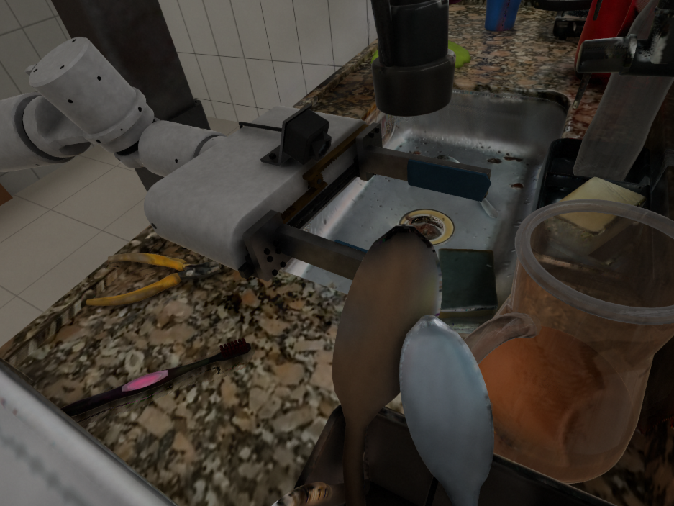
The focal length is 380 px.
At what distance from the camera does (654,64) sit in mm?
303

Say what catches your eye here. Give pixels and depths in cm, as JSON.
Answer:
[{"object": "black sink faucet", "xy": [408, 64], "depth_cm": 21.8}, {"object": "brown spoon", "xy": [372, 363], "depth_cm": 17.2}, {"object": "yellow-handled pliers", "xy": [180, 263], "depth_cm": 43.9}, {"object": "metal spoon", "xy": [442, 407], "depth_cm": 16.1}]

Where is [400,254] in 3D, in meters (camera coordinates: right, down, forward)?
(0.025, 0.000, 0.151)

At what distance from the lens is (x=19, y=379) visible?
0.302 m

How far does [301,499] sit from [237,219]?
0.143 m

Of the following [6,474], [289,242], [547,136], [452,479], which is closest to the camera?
[6,474]

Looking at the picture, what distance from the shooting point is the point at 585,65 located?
321mm

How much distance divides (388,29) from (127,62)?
0.587 metres

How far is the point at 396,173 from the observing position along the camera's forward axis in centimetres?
28.1

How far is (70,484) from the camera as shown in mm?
72

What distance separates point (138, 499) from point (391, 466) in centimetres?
20.0

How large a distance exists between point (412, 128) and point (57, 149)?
2.177ft

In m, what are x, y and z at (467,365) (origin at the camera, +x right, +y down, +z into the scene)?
(0.051, 0.044, 0.152)

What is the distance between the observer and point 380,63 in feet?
0.760

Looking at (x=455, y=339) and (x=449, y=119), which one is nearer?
(x=455, y=339)

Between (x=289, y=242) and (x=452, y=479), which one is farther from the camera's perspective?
(x=289, y=242)

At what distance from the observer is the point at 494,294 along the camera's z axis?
0.509 meters

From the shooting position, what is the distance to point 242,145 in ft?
0.948
